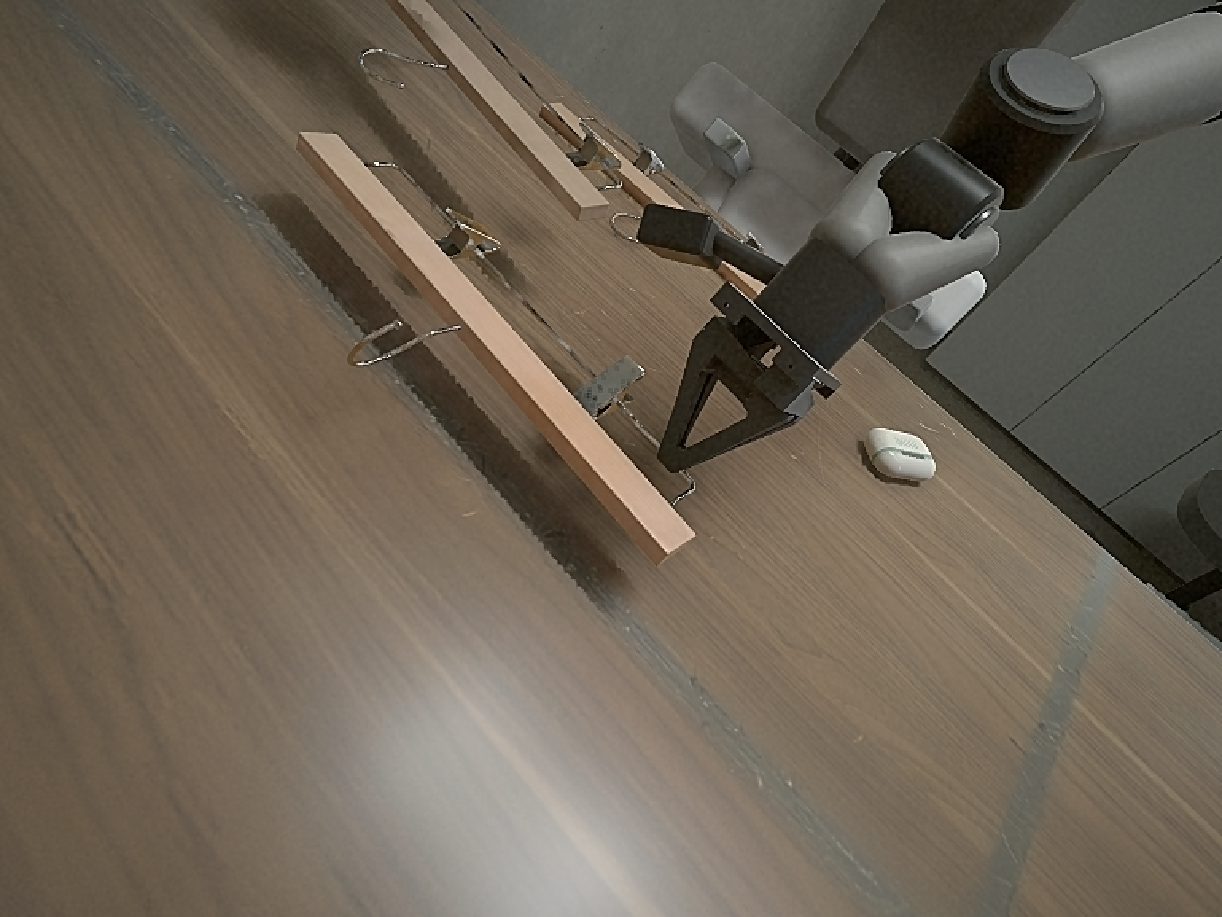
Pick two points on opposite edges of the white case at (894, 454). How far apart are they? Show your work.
True size: about 5.7 cm
Edge pixels: (865, 448), (933, 462)
Size in pixels = sqrt((933 - 865)^2 + (462 - 448)^2) = 69 px
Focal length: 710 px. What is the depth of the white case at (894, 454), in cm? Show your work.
Depth = focal length * true size / size in pixels = 710 * 5.7 / 69 = 58.7 cm
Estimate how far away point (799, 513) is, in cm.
50.8
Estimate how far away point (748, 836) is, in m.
0.340
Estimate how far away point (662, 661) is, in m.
0.382
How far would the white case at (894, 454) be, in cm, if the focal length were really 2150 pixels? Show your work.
Depth = focal length * true size / size in pixels = 2150 * 5.7 / 69 = 177.6 cm
